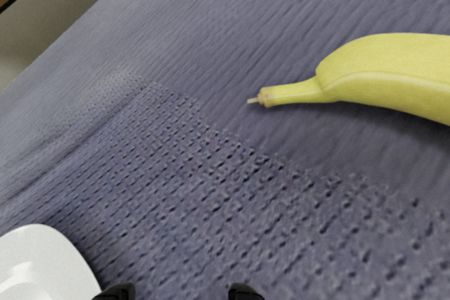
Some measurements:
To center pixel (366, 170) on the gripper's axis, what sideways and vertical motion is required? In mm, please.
100 mm right, 30 mm up
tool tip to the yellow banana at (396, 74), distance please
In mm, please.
approximately 142 mm
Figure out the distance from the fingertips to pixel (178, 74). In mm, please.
approximately 221 mm
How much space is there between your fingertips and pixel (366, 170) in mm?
approximately 120 mm
